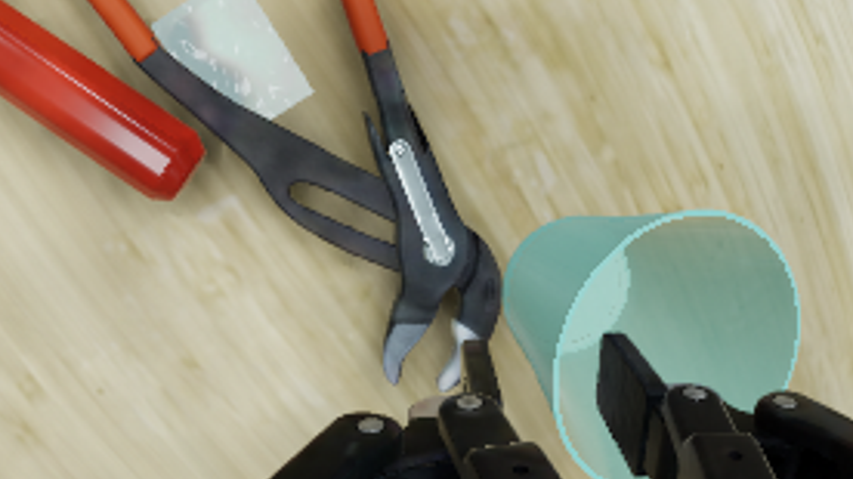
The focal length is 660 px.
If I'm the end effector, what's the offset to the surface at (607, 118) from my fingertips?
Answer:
Right by 1.4 in, then up by 2.4 in, then forward by 3.0 in
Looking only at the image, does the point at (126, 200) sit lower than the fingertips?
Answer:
No
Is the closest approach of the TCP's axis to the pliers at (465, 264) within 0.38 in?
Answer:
No
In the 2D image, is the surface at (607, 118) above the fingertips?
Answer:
Yes
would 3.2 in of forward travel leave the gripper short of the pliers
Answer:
No
